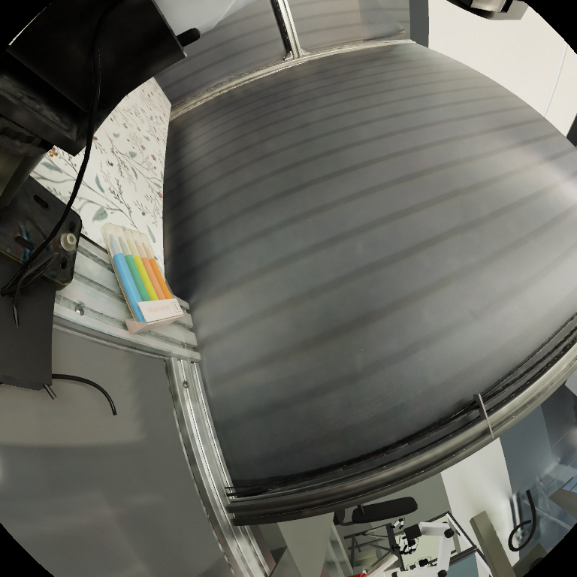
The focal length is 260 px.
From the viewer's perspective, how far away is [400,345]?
0.855ft

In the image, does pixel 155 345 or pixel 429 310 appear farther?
pixel 429 310

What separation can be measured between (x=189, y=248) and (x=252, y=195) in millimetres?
133

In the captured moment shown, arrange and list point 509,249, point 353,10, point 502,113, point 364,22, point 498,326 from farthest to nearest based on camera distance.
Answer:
1. point 364,22
2. point 353,10
3. point 502,113
4. point 509,249
5. point 498,326

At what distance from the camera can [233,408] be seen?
0.959ft

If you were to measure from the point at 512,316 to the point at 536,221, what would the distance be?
0.597ft

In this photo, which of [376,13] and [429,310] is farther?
[376,13]

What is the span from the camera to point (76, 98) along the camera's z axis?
0.223 ft

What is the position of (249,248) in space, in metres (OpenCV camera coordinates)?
(-0.055, -0.057, 0.356)

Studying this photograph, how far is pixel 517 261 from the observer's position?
0.252m

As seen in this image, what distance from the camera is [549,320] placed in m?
0.213

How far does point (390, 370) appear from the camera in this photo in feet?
0.835

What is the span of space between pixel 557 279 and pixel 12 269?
572 millimetres

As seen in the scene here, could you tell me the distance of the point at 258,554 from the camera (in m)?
0.199

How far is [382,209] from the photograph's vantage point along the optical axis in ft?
1.073

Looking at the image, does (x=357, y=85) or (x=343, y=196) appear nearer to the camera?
(x=343, y=196)

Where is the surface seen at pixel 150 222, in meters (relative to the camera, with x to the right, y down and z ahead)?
(-0.200, -0.097, 0.327)

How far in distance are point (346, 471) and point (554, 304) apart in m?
0.354

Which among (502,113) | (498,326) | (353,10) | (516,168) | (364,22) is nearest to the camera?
(498,326)

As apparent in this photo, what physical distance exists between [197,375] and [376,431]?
232mm

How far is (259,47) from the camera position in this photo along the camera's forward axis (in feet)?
1.842

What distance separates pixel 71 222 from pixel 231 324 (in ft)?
0.744

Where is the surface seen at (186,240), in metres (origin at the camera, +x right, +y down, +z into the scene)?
(-0.172, -0.081, 0.405)
